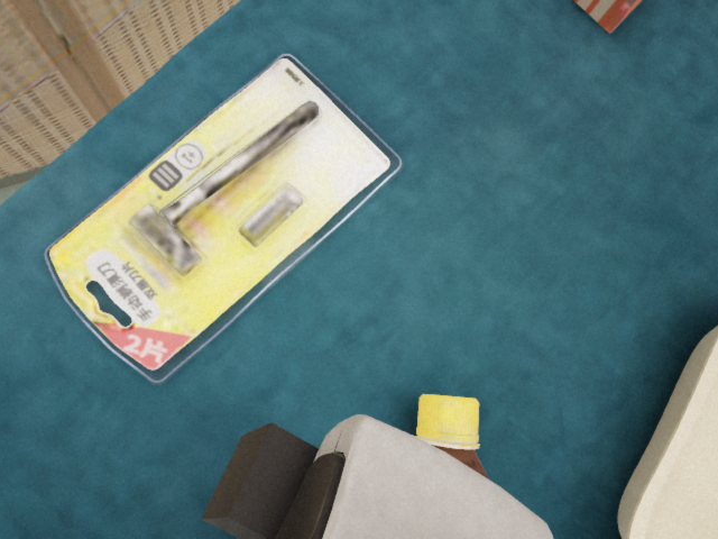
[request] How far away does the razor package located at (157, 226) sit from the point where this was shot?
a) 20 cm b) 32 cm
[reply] b
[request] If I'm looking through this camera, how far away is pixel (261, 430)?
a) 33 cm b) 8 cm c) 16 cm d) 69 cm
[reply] c
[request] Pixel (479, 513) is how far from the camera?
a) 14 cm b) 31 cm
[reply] a
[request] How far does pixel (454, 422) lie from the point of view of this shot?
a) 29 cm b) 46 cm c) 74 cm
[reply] a
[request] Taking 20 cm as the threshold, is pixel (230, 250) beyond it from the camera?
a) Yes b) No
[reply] a
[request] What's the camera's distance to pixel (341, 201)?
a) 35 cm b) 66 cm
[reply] a
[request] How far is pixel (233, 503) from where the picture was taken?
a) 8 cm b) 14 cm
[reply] b
